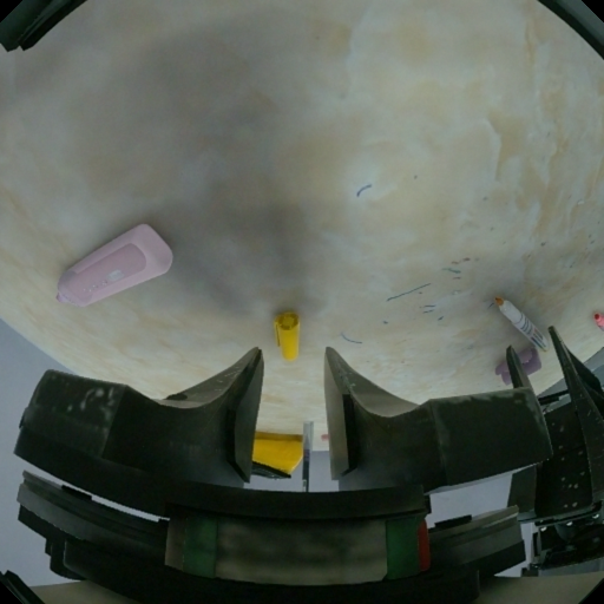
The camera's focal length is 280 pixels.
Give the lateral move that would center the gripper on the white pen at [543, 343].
right by 8.0 inches
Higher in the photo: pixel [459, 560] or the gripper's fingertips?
the gripper's fingertips
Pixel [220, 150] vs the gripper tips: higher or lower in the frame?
higher
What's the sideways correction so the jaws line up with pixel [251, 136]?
left by 0.4 inches
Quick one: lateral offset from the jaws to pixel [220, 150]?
left by 0.9 inches
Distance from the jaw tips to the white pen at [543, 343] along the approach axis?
0.6 inches
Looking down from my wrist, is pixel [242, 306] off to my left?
yep
